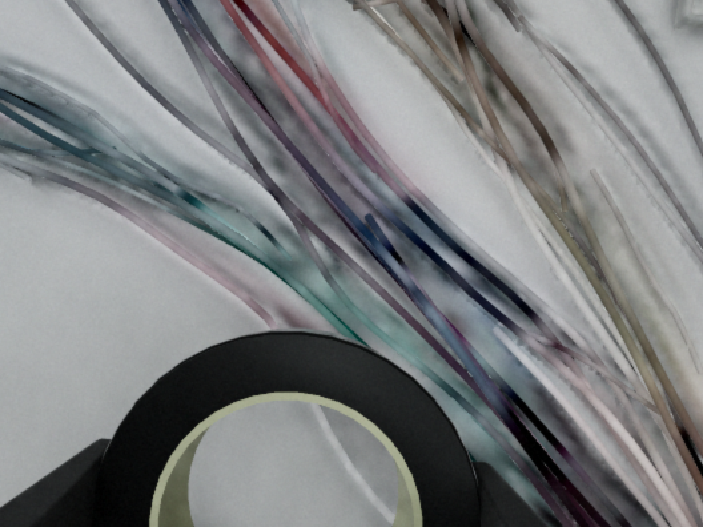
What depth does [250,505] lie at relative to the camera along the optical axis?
147 millimetres

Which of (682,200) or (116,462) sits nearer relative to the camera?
(116,462)

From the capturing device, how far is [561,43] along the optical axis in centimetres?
15.7

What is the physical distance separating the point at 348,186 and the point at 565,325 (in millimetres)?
59

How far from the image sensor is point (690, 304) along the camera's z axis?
0.153m

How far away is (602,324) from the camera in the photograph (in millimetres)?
152

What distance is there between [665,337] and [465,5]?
89mm

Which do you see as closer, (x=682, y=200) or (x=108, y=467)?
(x=108, y=467)

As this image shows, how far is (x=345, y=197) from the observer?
6.01 inches

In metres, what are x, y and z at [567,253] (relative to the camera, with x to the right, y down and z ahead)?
(0.051, -0.002, 0.153)

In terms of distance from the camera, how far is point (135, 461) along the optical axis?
0.091 m

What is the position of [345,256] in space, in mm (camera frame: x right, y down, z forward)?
(-1, -2, 143)

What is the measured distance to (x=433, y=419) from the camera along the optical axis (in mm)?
93

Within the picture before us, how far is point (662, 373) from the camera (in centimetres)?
14.4

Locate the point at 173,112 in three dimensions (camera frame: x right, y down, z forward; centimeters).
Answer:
(-4.0, -3.4, 14.8)

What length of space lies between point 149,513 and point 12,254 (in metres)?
0.087

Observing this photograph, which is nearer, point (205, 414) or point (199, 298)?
point (205, 414)

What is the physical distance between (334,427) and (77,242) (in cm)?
7.4

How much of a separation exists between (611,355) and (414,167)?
6.4 centimetres

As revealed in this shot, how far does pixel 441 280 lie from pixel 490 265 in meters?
0.012

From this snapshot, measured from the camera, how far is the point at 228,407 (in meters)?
0.093
